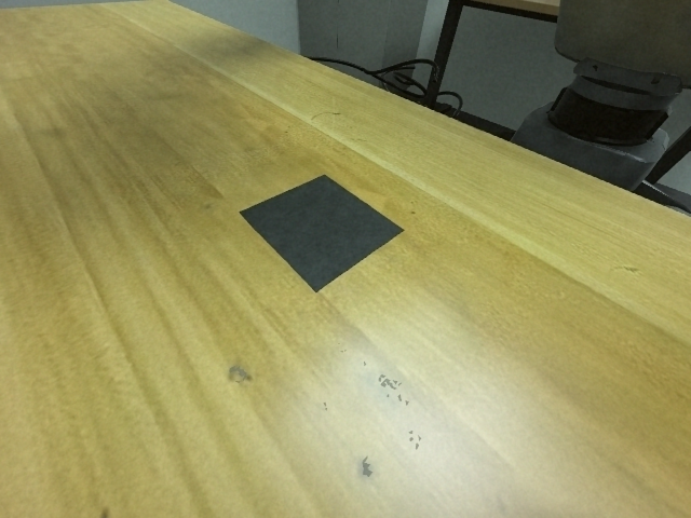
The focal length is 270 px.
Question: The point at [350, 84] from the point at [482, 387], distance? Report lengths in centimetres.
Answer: 24.7 centimetres

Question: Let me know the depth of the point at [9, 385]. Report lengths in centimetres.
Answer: 7.5 centimetres

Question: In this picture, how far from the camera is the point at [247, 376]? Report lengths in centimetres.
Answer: 7.9 centimetres

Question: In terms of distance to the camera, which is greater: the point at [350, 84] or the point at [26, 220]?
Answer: the point at [350, 84]

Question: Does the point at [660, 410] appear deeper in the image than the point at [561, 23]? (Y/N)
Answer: N

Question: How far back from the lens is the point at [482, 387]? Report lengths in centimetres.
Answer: 8.1 centimetres

